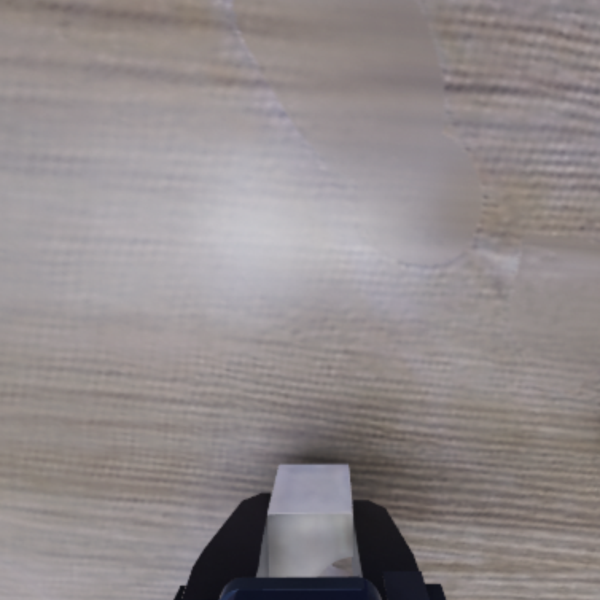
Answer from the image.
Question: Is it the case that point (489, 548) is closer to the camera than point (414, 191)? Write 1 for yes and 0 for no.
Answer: 0

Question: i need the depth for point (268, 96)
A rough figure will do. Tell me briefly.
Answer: It's 14 centimetres away.

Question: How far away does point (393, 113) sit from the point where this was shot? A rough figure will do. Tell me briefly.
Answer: 14 centimetres from the camera.

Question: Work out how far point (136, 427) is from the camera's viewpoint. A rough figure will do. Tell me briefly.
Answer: I'd estimate 17 centimetres.

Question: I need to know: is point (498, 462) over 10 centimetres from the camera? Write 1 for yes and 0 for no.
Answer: 1

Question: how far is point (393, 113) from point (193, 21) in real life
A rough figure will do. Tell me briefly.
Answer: I'd say 8 centimetres.

